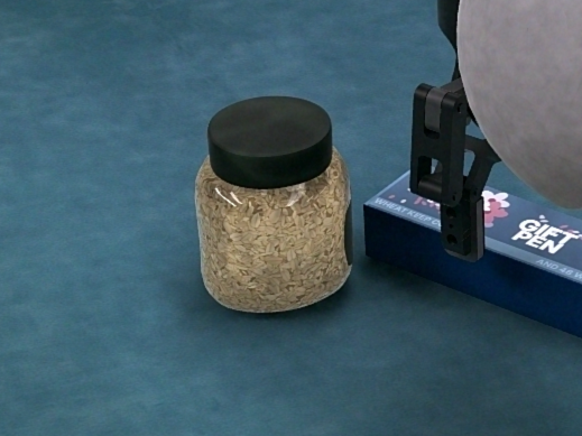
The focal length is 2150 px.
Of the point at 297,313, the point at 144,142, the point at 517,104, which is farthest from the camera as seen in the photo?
the point at 144,142

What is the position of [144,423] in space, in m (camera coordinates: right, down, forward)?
(-0.074, 0.103, 1.076)

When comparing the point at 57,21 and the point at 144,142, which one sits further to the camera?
the point at 57,21

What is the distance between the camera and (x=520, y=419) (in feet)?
3.48

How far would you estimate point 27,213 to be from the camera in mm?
1255

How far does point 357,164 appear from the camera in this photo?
4.205 ft

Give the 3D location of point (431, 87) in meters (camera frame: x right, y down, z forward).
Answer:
(0.069, -0.064, 1.053)

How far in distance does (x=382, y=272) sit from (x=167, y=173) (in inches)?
6.81

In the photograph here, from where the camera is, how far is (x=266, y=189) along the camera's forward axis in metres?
1.11

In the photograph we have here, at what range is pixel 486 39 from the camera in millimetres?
631

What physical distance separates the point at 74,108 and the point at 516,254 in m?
0.36

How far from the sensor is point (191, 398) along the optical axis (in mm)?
1091

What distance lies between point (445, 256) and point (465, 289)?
21 millimetres

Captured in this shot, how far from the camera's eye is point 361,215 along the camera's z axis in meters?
1.23

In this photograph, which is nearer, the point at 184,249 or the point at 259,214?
the point at 259,214

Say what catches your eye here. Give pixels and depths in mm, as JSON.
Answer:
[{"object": "clear jar", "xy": [314, 257], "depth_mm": 1130}]

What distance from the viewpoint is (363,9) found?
1.46m

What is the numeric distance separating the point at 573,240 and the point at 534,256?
0.03 meters
